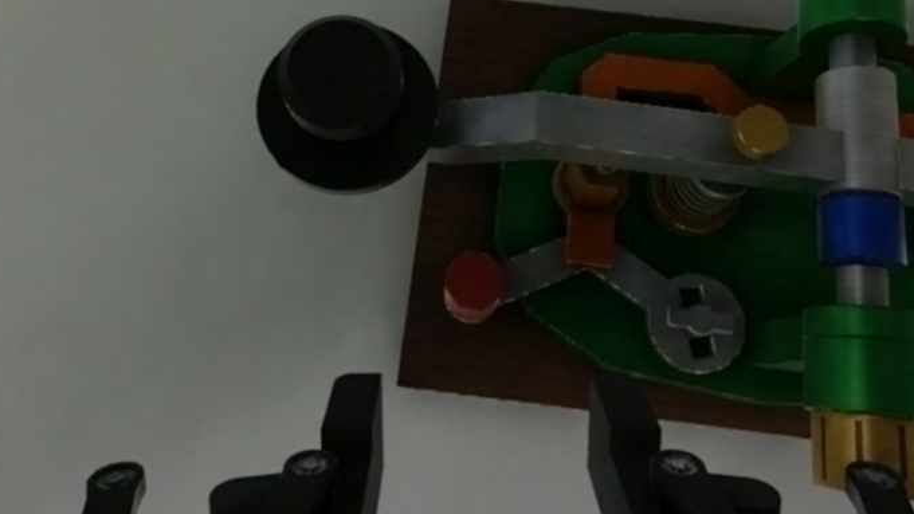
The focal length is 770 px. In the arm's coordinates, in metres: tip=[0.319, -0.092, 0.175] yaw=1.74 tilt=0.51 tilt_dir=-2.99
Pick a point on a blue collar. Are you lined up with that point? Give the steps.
Blue collar: at (846, 231)
Where the gripper would land: (470, 417)
Gap right in the picture ≈ 0.080 m
Gap up in the picture ≈ 0.038 m
Picture right, in the arm's axes = (cos(yaw), sin(yaw)) = (cos(1.74), sin(1.74)) = (-0.168, 0.986)
Picture up, in the arm's axes = (-sin(yaw), cos(yaw)) = (-0.986, -0.168)
Move = gap right × picture right + gap up × picture up = 0.080 × (-0.168, 0.986) + 0.038 × (-0.986, -0.168) = (-0.051, 0.072) m
New position = tip + move = (0.319, -0.092) + (-0.051, 0.072) = (0.268, -0.020) m
Distance to move = √((-0.051)² + 0.072²) = 0.088 m
Lined up (within 0.02 m)? 0.088 ≥ 0.02, so no
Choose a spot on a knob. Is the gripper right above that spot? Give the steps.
Knob: at (342, 77)
Where the gripper would land: (470, 417)
Gap right in the picture ≈ -0.028 m
Gap up in the picture ≈ 0.067 m
Picture right, in the arm's axes = (cos(yaw), sin(yaw)) = (cos(1.74), sin(1.74)) = (-0.168, 0.986)
Picture up, in the arm's axes = (-sin(yaw), cos(yaw)) = (-0.986, -0.168)
Move = gap right × picture right + gap up × picture up = -0.028 × (-0.168, 0.986) + 0.067 × (-0.986, -0.168) = (-0.061, -0.039) m
New position = tip + move = (0.319, -0.092) + (-0.061, -0.039) = (0.258, -0.131) m
Distance to move = √((-0.061)² + (-0.039)²) = 0.072 m
Lined up (within 0.02 m)? 0.072 ≥ 0.02, so no
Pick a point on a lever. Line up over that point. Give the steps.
Lever: at (831, 168)
Where the gripper would land: (470, 417)
Gap right in the picture ≈ 0.078 m
Gap up in the picture ≈ 0.053 m
Picture right, in the arm's axes = (cos(yaw), sin(yaw)) = (cos(1.74), sin(1.74)) = (-0.168, 0.986)
Picture up, in the arm's axes = (-sin(yaw), cos(yaw)) = (-0.986, -0.168)
Move = gap right × picture right + gap up × picture up = 0.078 × (-0.168, 0.986) + 0.053 × (-0.986, -0.168) = (-0.065, 0.068) m
New position = tip + move = (0.319, -0.092) + (-0.065, 0.068) = (0.254, -0.024) m
Distance to move = √((-0.065)² + 0.068²) = 0.094 m
Lined up before moving (within 0.02 m)? 0.094 ≥ 0.02, so no
